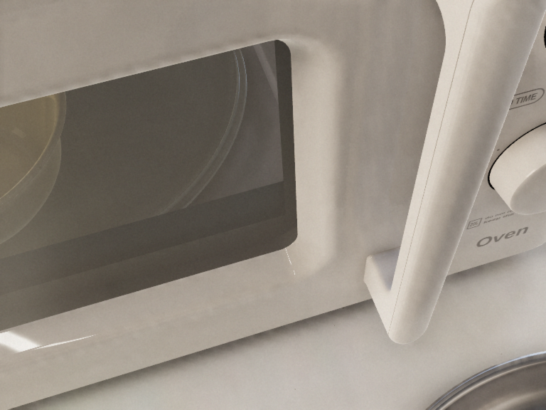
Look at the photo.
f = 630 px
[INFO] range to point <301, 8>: 161 mm.
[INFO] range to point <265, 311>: 300 mm.
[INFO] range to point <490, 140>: 175 mm.
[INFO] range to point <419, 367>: 324 mm.
